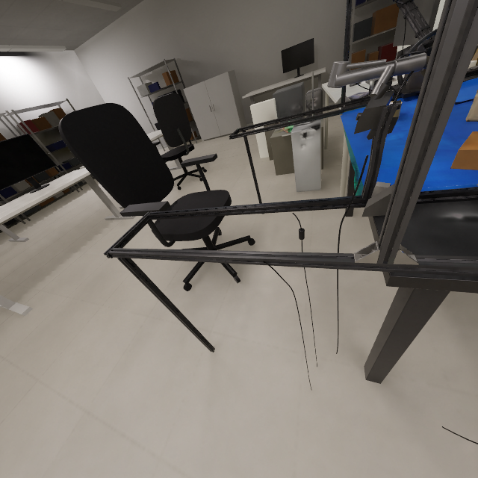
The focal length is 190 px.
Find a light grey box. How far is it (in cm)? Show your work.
Pixel: (303, 163)
Edge pixels: (292, 155), (320, 155)
Span in pixels = 320 − 292 = 28 px
Actual span ≈ 23.6 cm
Distance from the camera = focal length × actual span ÷ span in pixels = 190 × 23.6 ÷ 28 = 160.1 cm
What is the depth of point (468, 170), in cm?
41.0
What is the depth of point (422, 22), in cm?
80.8
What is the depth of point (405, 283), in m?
0.29
